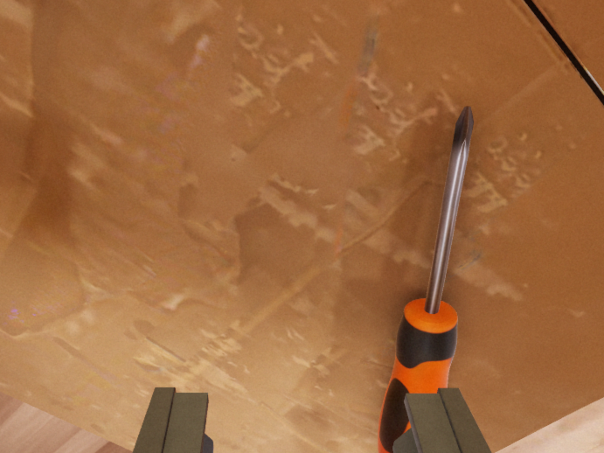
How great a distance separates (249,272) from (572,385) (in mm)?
161

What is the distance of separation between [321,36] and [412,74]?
3.0 cm

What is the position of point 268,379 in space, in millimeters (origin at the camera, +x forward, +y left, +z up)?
(217, 16, -71)

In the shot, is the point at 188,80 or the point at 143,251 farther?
the point at 143,251

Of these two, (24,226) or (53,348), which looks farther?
(53,348)

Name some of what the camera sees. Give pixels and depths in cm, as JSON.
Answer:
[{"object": "orange black screwdriver", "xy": [433, 351], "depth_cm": 18.2}]

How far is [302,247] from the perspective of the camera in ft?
0.590

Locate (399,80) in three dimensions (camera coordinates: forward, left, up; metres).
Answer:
(0.151, -0.029, 0.043)

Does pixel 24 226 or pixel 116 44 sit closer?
pixel 116 44

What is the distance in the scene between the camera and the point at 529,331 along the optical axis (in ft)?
0.685

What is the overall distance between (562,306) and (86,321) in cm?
19.5

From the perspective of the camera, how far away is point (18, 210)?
165mm

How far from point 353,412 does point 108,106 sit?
0.175 meters

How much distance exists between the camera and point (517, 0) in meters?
0.141

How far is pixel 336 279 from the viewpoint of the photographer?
189mm

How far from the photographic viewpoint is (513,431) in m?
0.246

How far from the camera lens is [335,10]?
0.457 feet

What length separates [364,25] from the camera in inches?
5.58
